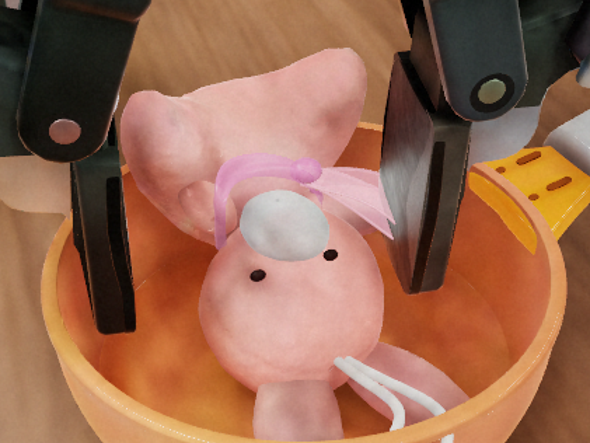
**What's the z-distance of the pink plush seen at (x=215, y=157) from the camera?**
17.5 cm

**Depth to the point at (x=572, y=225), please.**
22.9 cm

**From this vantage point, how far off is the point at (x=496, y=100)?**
14.7 cm

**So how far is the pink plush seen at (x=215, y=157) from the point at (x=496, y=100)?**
5.2 cm

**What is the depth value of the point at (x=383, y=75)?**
27.4 cm

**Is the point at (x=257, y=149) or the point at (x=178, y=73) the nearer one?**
The point at (x=257, y=149)

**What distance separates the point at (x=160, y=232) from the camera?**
20.8 cm

